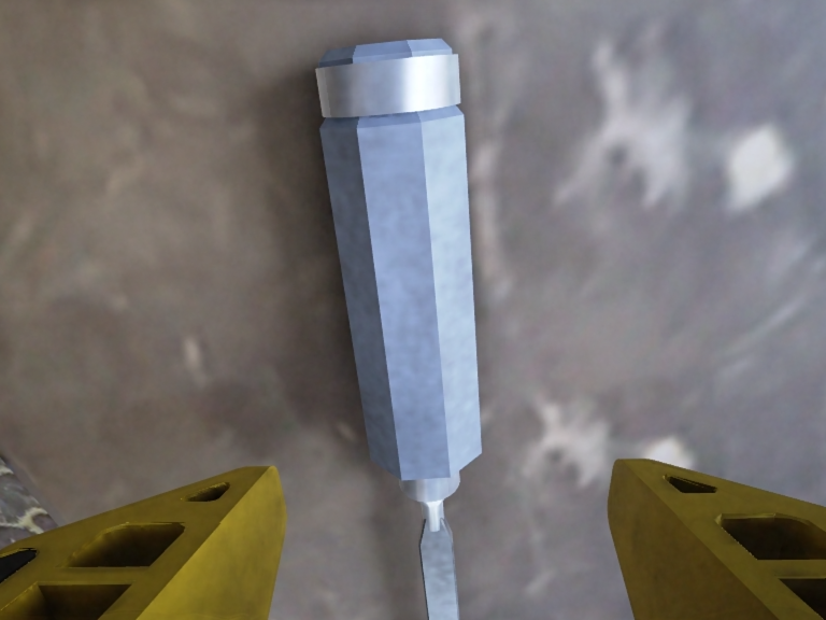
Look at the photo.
(1) How should the jaws travel relative to themselves to get to the chisel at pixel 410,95? (Unit: centimetres)
Solution: left: 0.7 cm / up: 5.9 cm / forward: 3.7 cm
(2) left or right to line up w/ the spot at pixel 17,431?
Solution: left
(3) Report the horizontal and vertical correction that brings the gripper in line with the spot at pixel 447,590. (Unit: centimetres)
Solution: right: 0.4 cm / down: 8.2 cm
(4) What's the approach-axis offset to the spot at pixel 447,590 from the fingertips? (Unit: centimetres)
Solution: 3.8 cm
(5) pointing at the spot at pixel 23,135: required horizontal and vertical move
(Unit: centimetres)
Solution: left: 10.1 cm / up: 4.7 cm
